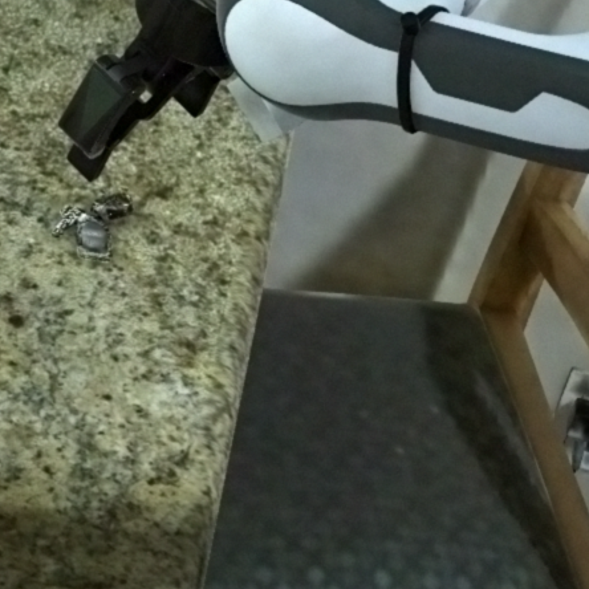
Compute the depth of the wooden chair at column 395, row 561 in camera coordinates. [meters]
Its depth is about 2.57 m.
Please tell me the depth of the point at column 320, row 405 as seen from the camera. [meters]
I'd say 2.69 m.
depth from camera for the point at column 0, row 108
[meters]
2.35 m or so.
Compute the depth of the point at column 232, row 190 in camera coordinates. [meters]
2.34 m.
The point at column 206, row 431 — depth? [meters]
Somewhere near 2.13 m.
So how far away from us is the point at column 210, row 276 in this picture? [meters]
About 2.26 m.
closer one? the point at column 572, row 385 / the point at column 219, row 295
The point at column 219, row 295 is closest.
